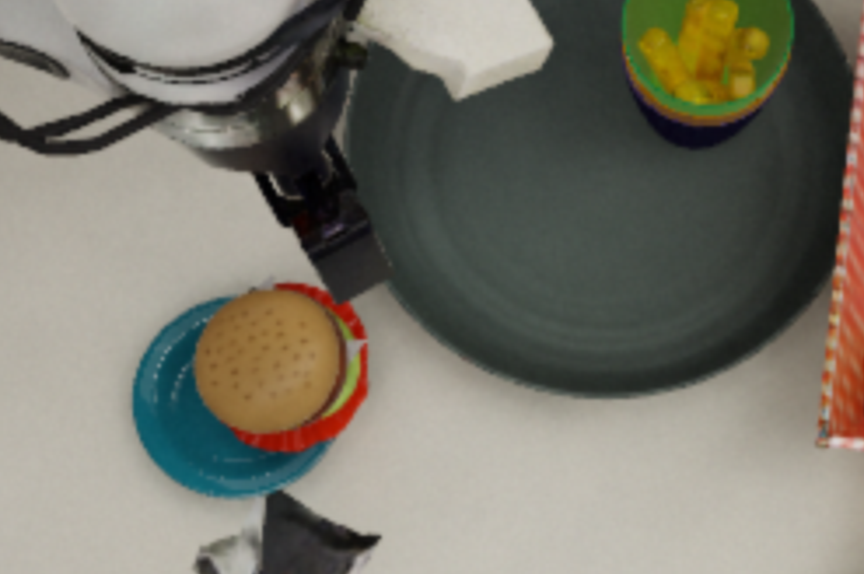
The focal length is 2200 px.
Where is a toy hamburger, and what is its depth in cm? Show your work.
Position in the image: (302, 393)
Endpoints: (192, 364), (366, 364)
Apparent span = 366 − 192 = 174 px
Real span ≈ 8.0 cm
Distance = focal length × real span / apparent span = 2200 × 8.0 / 174 = 101.1 cm
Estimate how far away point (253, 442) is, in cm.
103.2
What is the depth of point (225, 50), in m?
0.69
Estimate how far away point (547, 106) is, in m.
1.10
